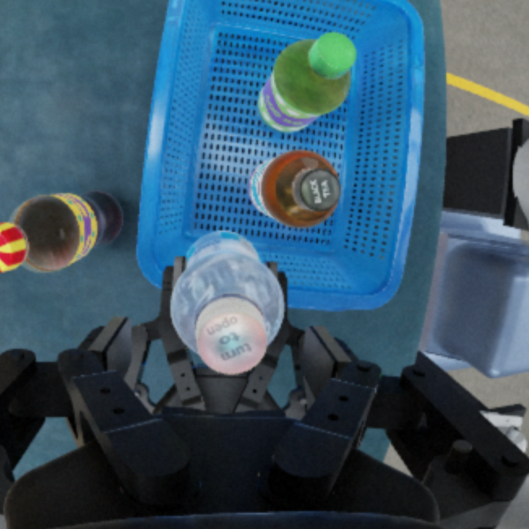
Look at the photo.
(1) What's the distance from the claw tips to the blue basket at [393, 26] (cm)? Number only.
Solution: 39.1
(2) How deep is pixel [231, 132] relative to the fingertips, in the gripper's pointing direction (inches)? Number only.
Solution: 11.3
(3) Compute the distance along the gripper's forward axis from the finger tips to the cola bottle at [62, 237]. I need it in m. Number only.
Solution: 0.108
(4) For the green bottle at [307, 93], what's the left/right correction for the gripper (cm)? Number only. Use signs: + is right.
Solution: +7.0
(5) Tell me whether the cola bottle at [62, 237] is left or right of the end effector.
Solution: left
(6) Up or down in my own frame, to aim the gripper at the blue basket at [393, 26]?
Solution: up
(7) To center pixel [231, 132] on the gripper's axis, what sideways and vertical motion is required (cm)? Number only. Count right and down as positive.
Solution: +2.0, -13.2
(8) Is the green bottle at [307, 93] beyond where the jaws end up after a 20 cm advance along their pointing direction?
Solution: No
